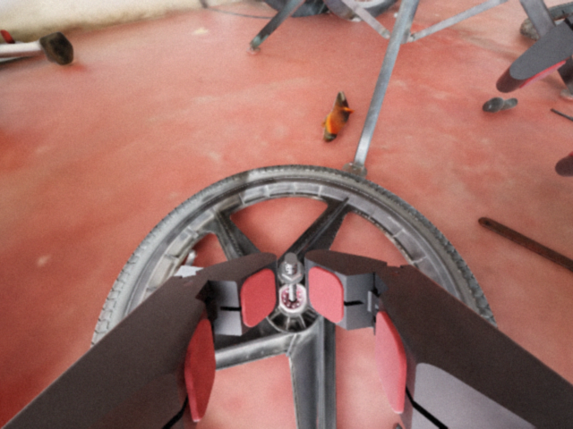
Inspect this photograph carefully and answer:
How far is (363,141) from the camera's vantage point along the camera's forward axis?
42.1 centimetres

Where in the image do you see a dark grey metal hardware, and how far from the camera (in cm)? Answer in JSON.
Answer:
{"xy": [495, 105], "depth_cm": 52.0}

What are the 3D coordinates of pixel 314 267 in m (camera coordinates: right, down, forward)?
(0.019, 0.036, 0.147)

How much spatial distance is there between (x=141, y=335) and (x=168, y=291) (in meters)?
0.03

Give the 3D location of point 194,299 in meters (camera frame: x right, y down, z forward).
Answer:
(-0.047, 0.043, 0.110)

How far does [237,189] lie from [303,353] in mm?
265

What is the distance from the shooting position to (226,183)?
377mm

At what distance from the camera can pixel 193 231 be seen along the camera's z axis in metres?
0.34

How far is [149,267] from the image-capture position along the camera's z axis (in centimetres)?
30.4

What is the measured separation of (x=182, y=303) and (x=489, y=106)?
2.496 ft

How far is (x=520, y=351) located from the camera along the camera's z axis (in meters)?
0.07

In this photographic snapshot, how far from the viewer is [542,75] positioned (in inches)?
9.19

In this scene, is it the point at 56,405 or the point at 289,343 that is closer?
the point at 56,405

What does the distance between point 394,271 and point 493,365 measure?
63mm

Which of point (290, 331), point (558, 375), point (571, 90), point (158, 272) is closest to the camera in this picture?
point (558, 375)

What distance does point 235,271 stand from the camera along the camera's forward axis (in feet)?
0.47

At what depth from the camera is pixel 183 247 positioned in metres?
0.33

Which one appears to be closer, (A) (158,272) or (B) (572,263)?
(A) (158,272)

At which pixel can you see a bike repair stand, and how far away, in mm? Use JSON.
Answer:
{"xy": [356, 169], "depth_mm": 428}
